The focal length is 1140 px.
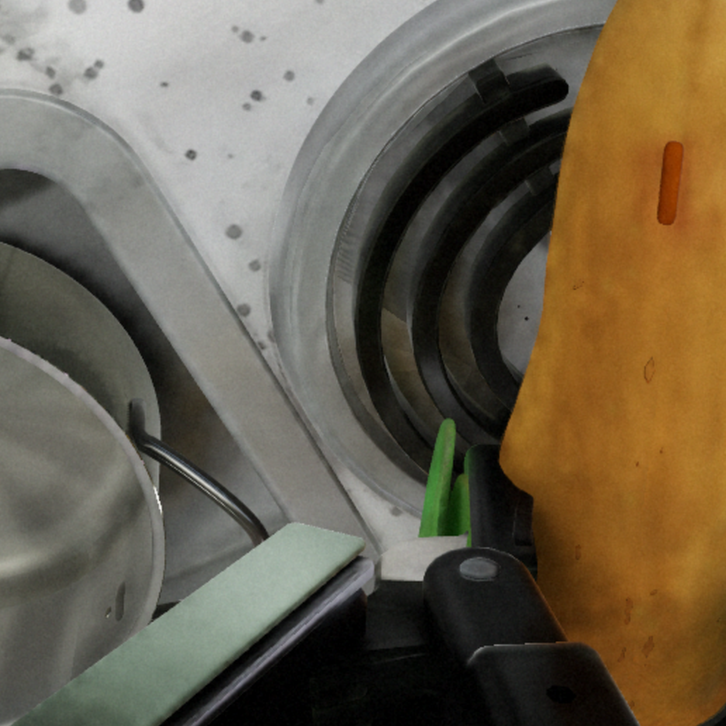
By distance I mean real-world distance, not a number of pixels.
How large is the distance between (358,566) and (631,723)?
3.8 cm

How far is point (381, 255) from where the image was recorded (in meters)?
0.216

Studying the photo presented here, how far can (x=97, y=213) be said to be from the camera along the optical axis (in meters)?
0.225

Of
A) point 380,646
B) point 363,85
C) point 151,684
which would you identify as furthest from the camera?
point 363,85

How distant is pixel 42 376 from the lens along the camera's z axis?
317 millimetres

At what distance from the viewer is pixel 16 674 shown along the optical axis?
1.024ft

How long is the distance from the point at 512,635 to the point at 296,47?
137mm

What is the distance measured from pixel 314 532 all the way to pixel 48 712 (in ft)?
0.125

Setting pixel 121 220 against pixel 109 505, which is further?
pixel 109 505

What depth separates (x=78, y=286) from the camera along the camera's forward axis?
11.58 inches

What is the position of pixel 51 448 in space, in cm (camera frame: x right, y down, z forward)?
(-8.9, 2.4, 32.8)

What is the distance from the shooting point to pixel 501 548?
0.441 feet

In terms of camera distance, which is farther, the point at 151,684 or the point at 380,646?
the point at 380,646

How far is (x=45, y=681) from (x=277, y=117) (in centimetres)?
17.0

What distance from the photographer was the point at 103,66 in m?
0.213

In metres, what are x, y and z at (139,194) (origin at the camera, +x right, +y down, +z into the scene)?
(-0.043, -0.033, 0.224)

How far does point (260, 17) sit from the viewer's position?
8.31 inches
